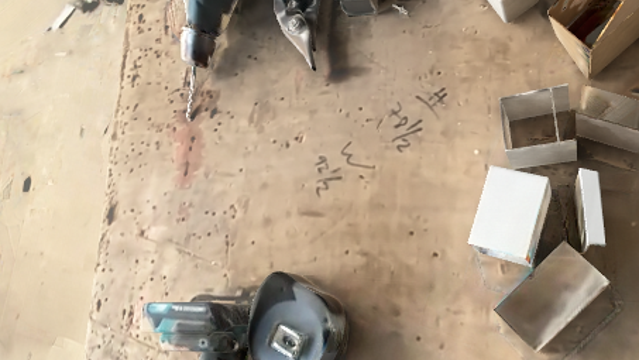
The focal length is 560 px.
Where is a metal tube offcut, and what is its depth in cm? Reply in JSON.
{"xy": [549, 309], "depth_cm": 40.8}
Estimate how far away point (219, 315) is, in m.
0.47
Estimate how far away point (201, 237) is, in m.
0.56
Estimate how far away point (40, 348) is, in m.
1.69
